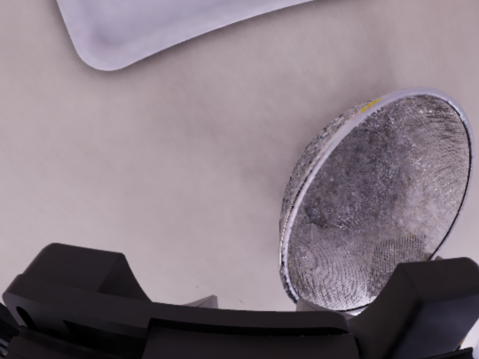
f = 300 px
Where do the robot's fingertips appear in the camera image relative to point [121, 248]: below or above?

The robot's fingertips appear below point [121, 248] in the camera image.

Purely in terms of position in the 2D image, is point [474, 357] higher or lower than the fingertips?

In the 2D image, point [474, 357] appears lower than the fingertips.

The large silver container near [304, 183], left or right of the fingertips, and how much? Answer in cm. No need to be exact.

Estimate: 3 centimetres to the right.

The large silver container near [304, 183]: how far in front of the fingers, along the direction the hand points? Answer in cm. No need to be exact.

The large silver container near [304, 183] is 5 centimetres ahead.

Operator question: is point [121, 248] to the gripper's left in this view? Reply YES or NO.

YES

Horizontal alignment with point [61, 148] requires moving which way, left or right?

Going by the photo, left.

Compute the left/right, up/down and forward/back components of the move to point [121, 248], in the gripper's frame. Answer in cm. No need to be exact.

In the gripper's frame, the offset from the fingertips to point [121, 248] is 12 centimetres to the left, 3 centimetres down and 8 centimetres forward.

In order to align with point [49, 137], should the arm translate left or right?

Left, no doubt.

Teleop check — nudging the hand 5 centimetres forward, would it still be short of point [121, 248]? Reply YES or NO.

YES

